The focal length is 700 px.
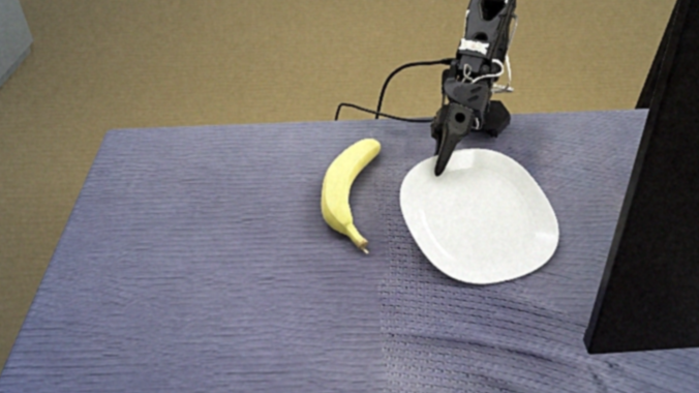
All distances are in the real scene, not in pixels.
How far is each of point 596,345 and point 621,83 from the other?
2237 millimetres

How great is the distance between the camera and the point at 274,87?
266.7 cm

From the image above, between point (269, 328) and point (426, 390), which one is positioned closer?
point (426, 390)

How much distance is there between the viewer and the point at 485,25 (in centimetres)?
102.6

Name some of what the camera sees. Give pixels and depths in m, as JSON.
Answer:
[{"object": "white plate", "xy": [483, 242], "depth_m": 0.930}, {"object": "yellow banana", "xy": [332, 191], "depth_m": 0.982}]

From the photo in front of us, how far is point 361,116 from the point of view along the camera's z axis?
2497 millimetres

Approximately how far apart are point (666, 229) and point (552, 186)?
531 millimetres

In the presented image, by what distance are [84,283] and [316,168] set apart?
0.373 m

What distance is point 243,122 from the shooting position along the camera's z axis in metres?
2.493

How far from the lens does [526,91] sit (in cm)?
258.4

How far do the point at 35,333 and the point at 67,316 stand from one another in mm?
40

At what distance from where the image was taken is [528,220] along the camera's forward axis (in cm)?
95.0

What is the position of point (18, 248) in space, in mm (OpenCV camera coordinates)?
(-954, 150, 2041)

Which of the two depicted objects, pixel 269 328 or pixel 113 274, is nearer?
pixel 269 328

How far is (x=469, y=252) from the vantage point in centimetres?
92.1

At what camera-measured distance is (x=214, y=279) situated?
915 millimetres

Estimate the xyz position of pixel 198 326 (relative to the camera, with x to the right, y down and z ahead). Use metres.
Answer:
(-0.184, 0.157, 0.857)

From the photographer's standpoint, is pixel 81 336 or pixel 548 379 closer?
pixel 548 379
